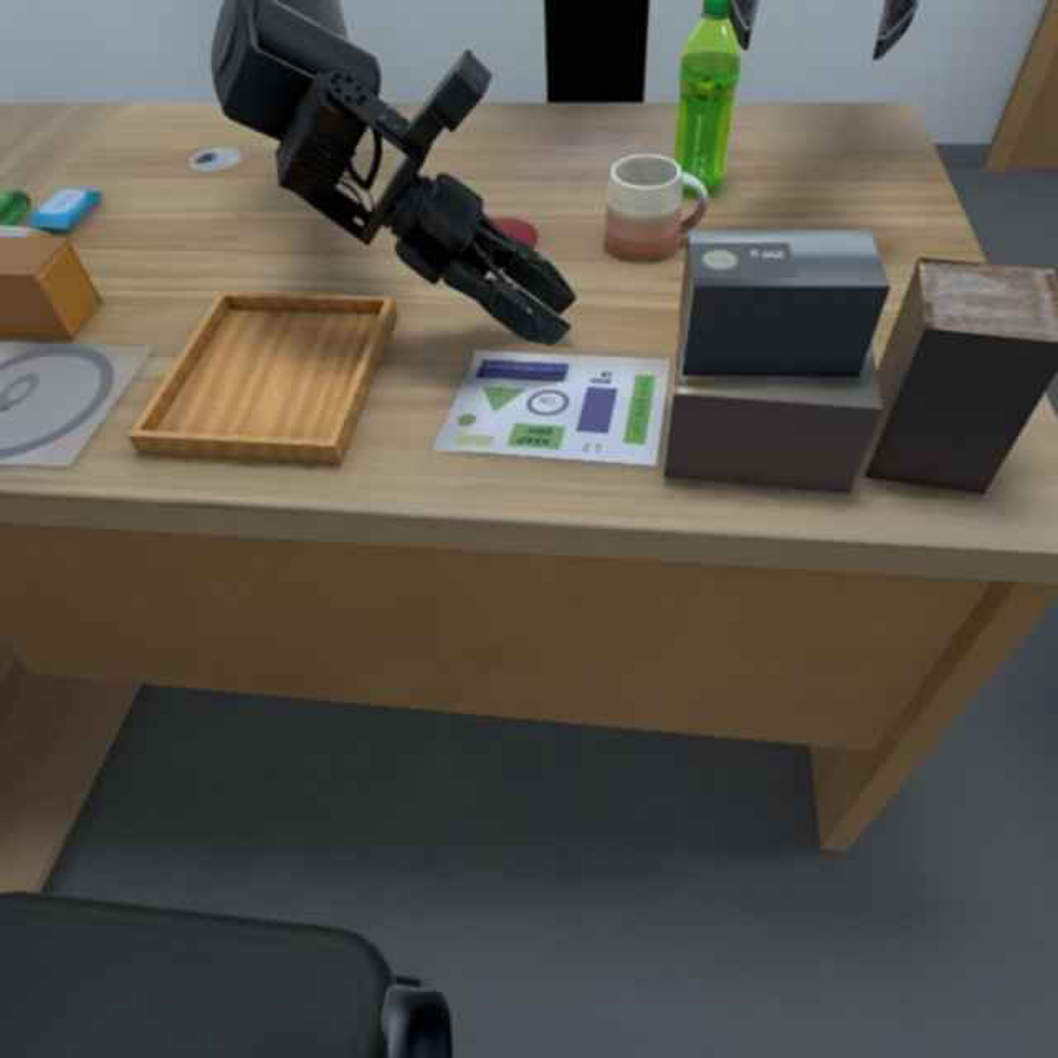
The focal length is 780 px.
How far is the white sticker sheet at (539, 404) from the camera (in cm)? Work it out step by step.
Real size ~ 19.4 cm
Endpoints: (454, 398), (662, 413)
Size in the image = sqrt((662 - 454)**2 + (413 - 398)**2) = 209 px
Depth = focal length * real size / size in the image = 780 * 19.4 / 209 = 72.4 cm
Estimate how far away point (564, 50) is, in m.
1.15
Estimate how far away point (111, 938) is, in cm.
76.1
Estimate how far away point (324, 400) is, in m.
0.73
